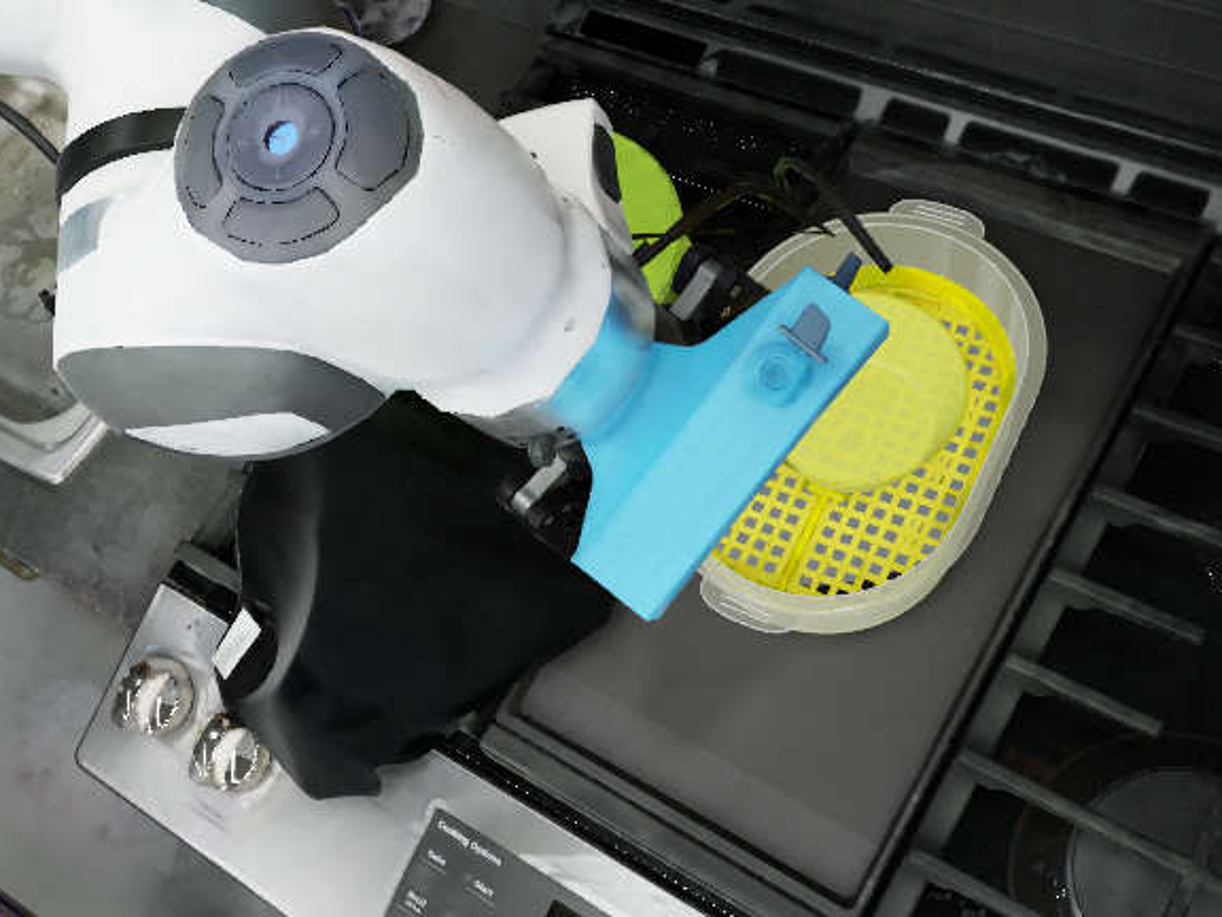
How wide must the gripper open to fit around the stove knob near (160,699)? -> About 1.9 in, judging by the image.
Let me know the depth of the stove knob near (160,699). -> It's 34.2 in away.
Say the depth of the clear plastic container near (904,228). -> It's roughly 31.3 in from the lens.
